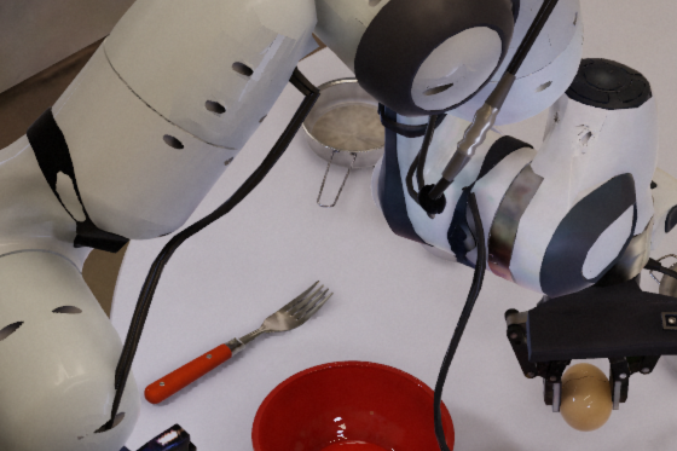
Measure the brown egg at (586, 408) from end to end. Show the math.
Actual size ≈ 4.4 cm
Edges: (586, 377), (586, 431)
Apparent size = 431 − 377 = 54 px
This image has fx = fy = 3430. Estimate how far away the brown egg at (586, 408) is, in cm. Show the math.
Depth = focal length × actual size / apparent size = 3430 × 4.4 / 54 = 279.5 cm
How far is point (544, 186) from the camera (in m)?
2.494
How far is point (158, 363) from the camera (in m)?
2.893
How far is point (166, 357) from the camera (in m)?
2.898
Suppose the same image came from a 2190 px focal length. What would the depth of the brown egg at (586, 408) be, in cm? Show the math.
Depth = focal length × actual size / apparent size = 2190 × 4.4 / 54 = 178.4 cm
